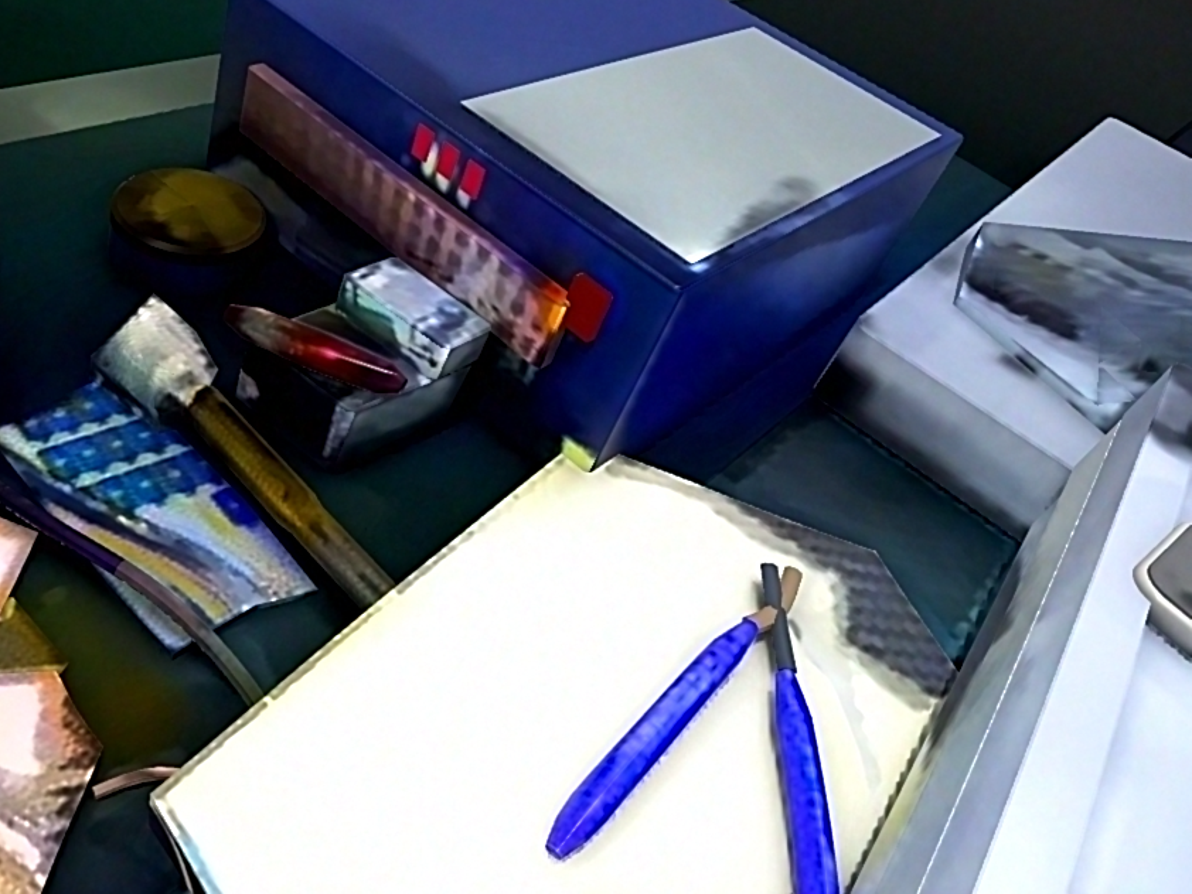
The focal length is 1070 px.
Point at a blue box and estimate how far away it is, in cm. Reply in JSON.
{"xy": [364, 157], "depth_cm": 38.9}
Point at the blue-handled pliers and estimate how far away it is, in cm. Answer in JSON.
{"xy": [725, 652], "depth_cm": 32.1}
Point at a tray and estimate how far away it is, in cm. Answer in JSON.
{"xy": [939, 801], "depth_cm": 25.1}
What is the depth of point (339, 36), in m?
0.394
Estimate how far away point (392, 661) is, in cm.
29.8
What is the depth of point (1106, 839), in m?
0.218
